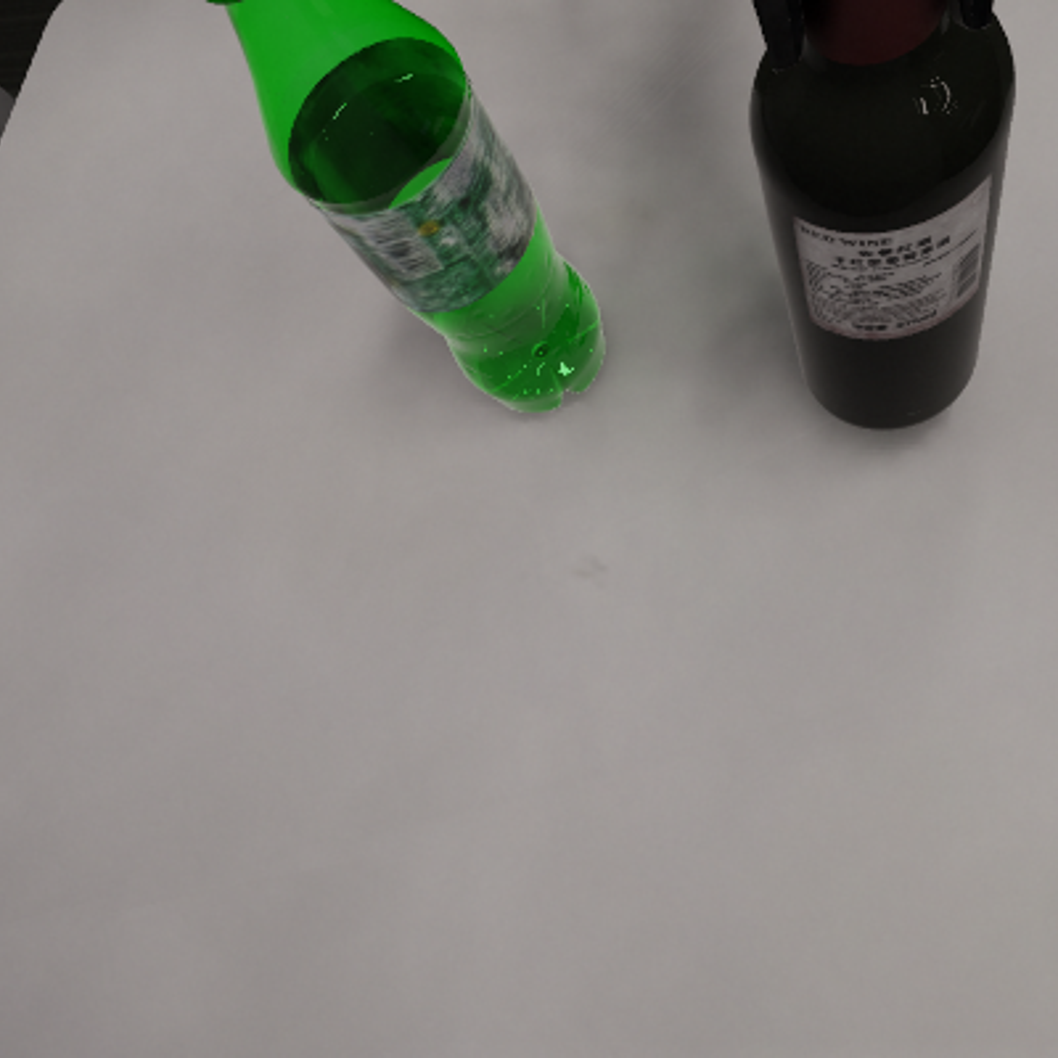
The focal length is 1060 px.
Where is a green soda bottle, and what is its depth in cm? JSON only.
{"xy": [408, 165], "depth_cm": 29.8}
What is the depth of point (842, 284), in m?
0.281
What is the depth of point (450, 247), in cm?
33.5
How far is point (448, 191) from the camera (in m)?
0.315
